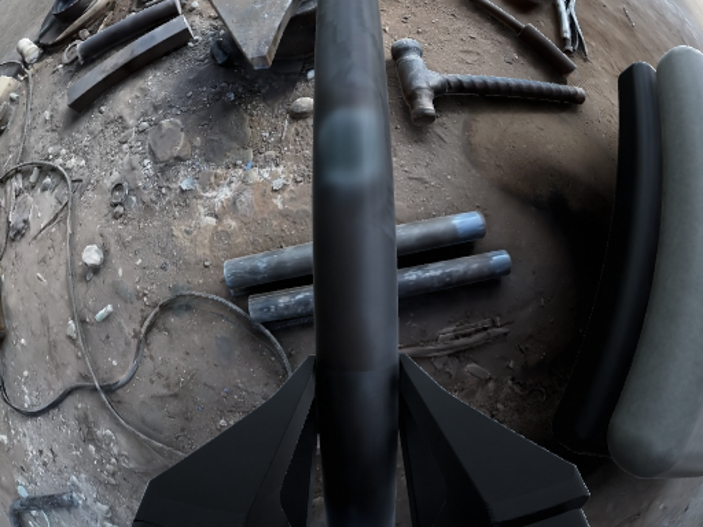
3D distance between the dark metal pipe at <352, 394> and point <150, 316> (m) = 0.328
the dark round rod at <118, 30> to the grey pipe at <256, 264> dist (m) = 0.453
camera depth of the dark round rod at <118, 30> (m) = 0.323
